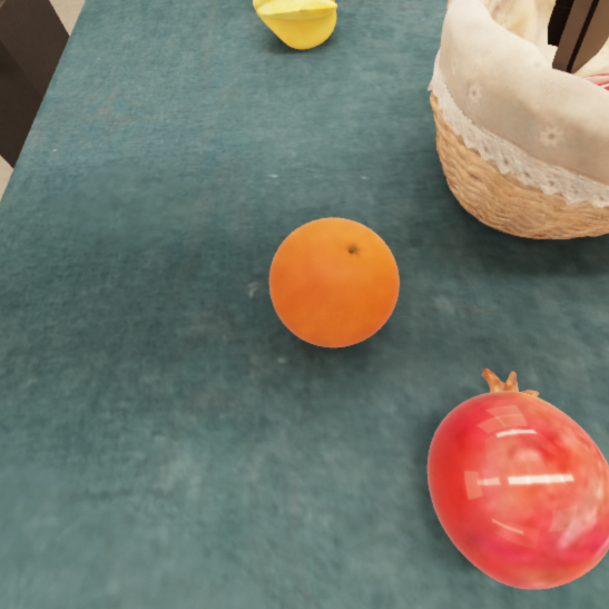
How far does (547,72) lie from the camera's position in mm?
159

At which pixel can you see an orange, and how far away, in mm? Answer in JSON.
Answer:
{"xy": [352, 296], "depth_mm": 181}

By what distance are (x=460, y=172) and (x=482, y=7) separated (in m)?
0.091

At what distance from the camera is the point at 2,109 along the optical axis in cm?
53.4

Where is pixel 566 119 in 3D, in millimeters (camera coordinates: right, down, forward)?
(121, -85, 158)

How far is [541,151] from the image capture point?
0.176m

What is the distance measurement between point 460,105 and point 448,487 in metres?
0.204

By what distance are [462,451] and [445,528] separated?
3.6 cm

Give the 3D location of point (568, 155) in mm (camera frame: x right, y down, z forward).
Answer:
(131, -74, 170)

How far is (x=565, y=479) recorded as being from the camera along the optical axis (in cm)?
13.2

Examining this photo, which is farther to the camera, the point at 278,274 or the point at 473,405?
the point at 278,274

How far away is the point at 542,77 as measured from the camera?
160 mm

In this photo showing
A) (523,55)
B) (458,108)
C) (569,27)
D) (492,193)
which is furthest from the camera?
(492,193)

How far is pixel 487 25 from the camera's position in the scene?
0.589ft

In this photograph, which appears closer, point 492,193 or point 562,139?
point 562,139

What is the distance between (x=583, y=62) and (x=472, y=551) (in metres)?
0.187

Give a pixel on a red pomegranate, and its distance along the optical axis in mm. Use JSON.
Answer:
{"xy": [550, 512], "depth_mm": 129}

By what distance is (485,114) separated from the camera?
0.188 m

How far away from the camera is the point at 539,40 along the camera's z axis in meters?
0.280

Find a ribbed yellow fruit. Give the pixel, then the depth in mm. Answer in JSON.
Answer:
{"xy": [294, 9], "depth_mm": 342}
